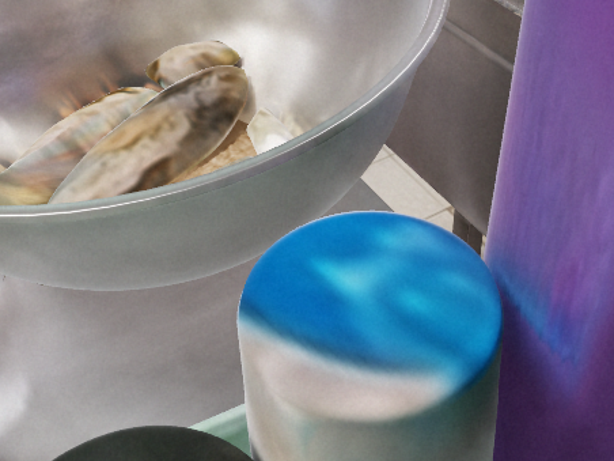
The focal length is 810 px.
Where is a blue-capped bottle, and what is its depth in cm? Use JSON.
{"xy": [410, 408], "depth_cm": 14.7}
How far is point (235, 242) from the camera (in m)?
0.313
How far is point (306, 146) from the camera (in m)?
0.277
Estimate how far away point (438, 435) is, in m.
0.155
